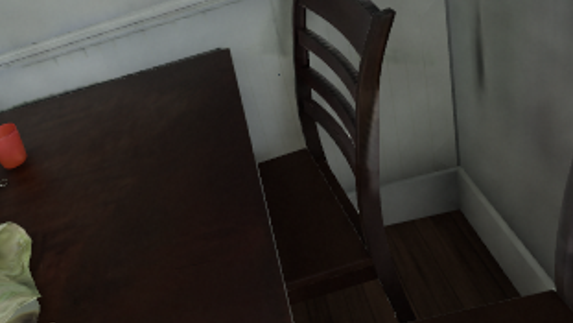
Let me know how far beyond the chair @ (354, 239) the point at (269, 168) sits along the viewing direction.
23.9 cm
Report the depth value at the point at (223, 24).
128.3 cm
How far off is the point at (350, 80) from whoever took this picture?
94.0 cm
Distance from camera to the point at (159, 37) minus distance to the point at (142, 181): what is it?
38.2 cm
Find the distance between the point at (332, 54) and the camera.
103.1 cm
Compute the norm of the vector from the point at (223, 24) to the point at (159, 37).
17.9 cm
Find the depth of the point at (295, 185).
127.4 cm
